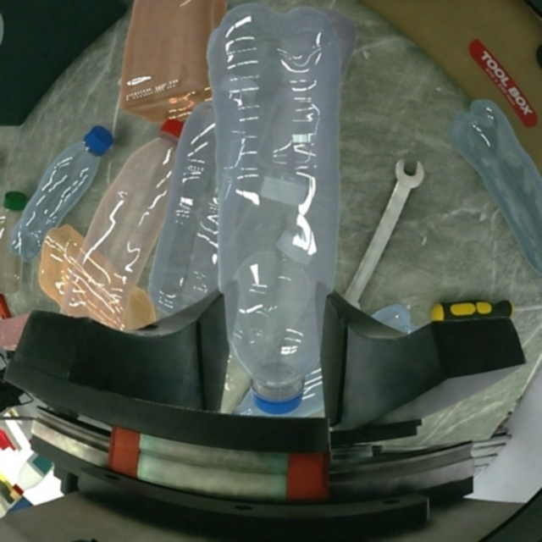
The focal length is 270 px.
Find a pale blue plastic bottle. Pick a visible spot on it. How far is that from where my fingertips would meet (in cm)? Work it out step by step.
Where the fingertips would meet: at (277, 277), depth ≈ 14.5 cm
Pale blue plastic bottle: at (290, 140), depth ≈ 9.1 cm
Forward = object depth − fingertip depth = 9.1 − 14.5 = -5.4 cm
Right of the fingertips ≈ 0.4 cm
Down from the fingertips ≈ -5.2 cm
Total distance = √(forward² + right² + down²) = √((-5.4)² + 0.4² + (-5.2)²) = 7.5 cm
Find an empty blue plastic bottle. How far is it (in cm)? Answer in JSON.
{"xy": [58, 178], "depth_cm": 20.6}
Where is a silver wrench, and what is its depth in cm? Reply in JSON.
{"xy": [357, 281], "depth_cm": 24.0}
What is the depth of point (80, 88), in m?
0.226
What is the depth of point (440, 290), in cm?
23.4
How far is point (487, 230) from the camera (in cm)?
21.0
